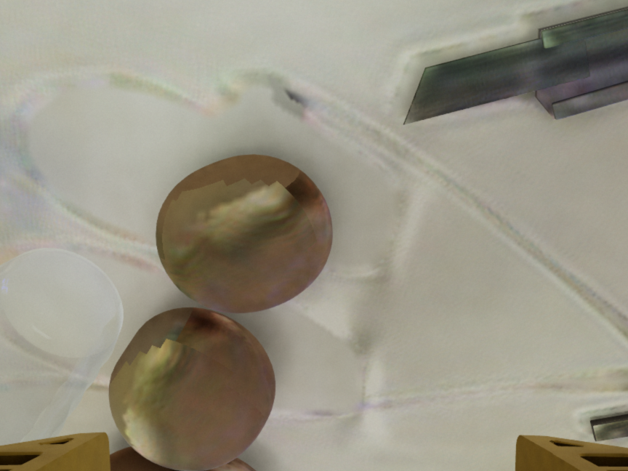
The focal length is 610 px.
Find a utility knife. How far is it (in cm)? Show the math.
Position in the image: (594, 46)
Edge pixels: (540, 28), (562, 118)
Apparent size = √((562 - 540)² + (118 - 28)²) = 93 px
Real size ≈ 3.1 cm
Distance = focal length · real size / apparent size = 610 · 3.1 / 93 = 20.3 cm
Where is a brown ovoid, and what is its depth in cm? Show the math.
Position in the image: (238, 257)
Edge pixels: (166, 273), (322, 195)
Apparent size = √((322 - 166)² + (273 - 195)²) = 174 px
Real size ≈ 5.7 cm
Distance = focal length · real size / apparent size = 610 · 5.7 / 174 = 20.0 cm
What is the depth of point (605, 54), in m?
0.19
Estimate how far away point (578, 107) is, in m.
0.20
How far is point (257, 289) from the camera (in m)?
0.19
